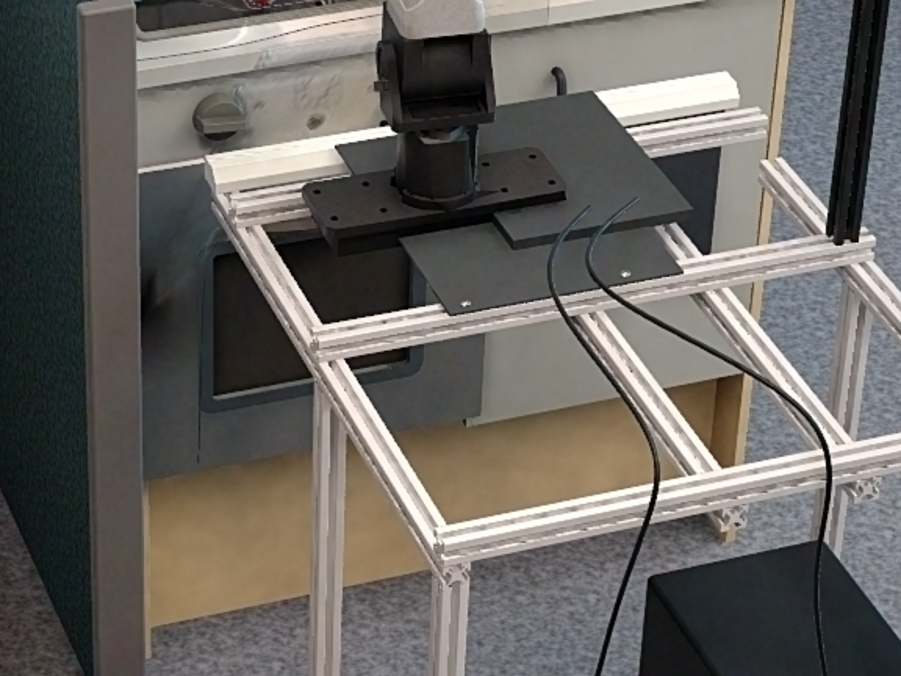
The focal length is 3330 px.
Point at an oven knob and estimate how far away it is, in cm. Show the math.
Location: (221, 122)
Edges: (195, 128), (240, 105)
Apparent span = sqrt((240 - 195)**2 + (128 - 105)**2) = 51 px
Physical span ~ 4.2 cm
Depth = focal length * physical span / apparent span = 3330 * 4.2 / 51 = 274.2 cm
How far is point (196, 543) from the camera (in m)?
3.108
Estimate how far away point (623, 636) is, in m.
3.161
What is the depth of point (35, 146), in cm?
287.7
